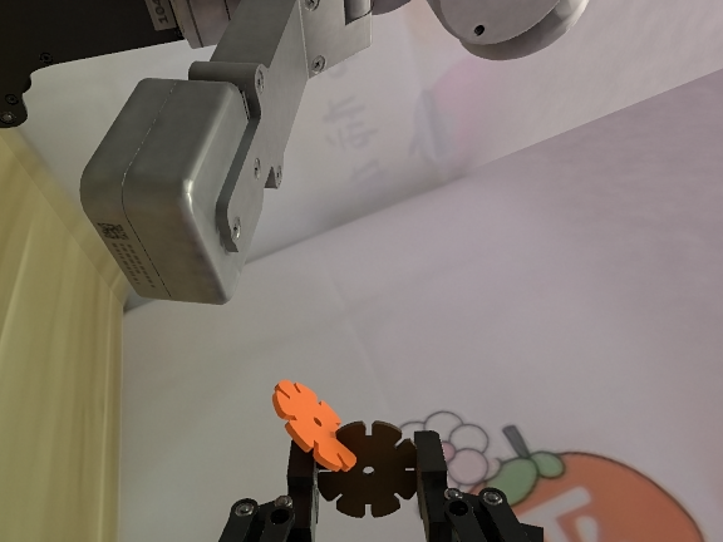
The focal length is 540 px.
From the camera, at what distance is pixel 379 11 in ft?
0.720

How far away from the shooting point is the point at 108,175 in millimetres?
107

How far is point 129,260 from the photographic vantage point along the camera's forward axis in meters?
0.121

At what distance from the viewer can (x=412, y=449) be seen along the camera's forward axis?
6.40 inches

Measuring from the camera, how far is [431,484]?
153mm

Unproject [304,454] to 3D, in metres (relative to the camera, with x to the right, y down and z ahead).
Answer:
(-0.017, 0.055, 0.162)

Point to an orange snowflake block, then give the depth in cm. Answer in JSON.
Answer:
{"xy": [286, 398], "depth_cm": 15.6}

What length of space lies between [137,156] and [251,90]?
0.035m

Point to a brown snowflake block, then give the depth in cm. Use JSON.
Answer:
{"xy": [379, 487], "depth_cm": 16.5}

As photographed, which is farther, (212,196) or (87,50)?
(87,50)

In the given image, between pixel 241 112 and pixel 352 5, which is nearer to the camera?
pixel 241 112

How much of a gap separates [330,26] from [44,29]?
0.109m

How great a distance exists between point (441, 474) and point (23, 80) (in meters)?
0.212

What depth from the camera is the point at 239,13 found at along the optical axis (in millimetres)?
156

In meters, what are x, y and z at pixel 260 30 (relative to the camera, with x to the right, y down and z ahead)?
(-0.028, -0.067, 0.150)

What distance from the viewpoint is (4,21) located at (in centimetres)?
19.1

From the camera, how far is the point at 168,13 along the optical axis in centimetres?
20.4

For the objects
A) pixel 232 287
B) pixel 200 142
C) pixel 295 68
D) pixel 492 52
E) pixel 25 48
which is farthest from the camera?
pixel 492 52

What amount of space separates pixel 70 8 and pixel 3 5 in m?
0.021
